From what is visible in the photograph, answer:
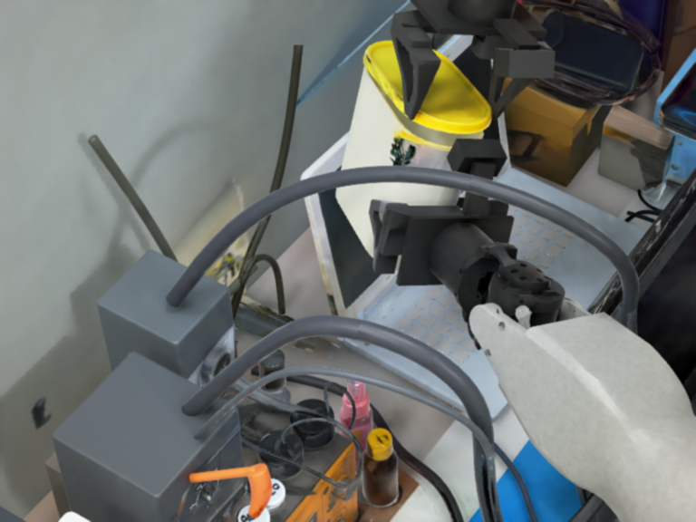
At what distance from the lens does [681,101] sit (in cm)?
176.9

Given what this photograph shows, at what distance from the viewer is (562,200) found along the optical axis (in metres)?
1.86

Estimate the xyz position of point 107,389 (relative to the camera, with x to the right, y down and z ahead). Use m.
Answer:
(-0.212, 0.113, 1.391)

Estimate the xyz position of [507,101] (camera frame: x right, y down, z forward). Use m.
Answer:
(0.140, -0.141, 1.392)

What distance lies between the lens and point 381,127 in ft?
4.71

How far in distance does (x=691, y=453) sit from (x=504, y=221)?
32.5 cm

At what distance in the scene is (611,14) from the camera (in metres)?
1.95

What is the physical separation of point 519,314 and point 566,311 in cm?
7.2

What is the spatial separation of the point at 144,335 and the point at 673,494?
0.53 metres

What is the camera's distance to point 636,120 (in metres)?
1.85

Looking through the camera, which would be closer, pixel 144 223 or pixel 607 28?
pixel 144 223

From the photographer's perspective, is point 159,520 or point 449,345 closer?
point 159,520

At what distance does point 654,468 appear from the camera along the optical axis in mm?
1153

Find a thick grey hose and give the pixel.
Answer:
(204, 257)

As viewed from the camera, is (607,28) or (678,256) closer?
(678,256)

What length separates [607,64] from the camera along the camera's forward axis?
187.4cm

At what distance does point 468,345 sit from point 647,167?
330 millimetres

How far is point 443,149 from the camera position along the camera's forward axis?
1.39m
